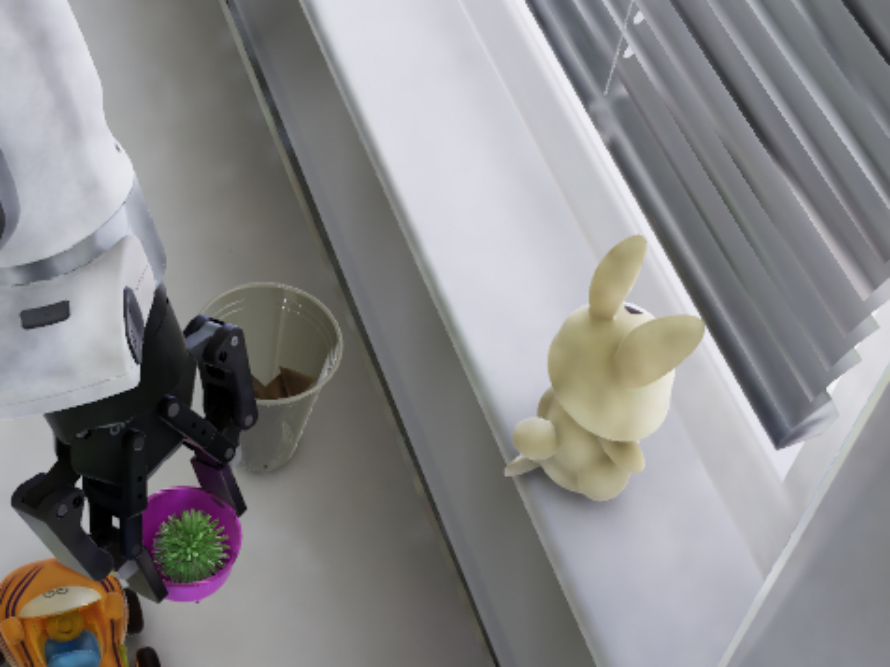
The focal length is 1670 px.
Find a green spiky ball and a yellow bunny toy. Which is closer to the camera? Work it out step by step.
Green spiky ball: at (174, 544), depth: about 84.6 cm
Yellow bunny toy: at (638, 355), depth: about 68.0 cm
Depths: 68.0 < 84.6
Answer: yellow bunny toy
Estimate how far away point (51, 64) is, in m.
0.643
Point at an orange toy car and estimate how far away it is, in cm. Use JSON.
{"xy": [62, 604], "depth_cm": 97.2}
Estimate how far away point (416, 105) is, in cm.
92.2
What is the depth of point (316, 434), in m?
1.136
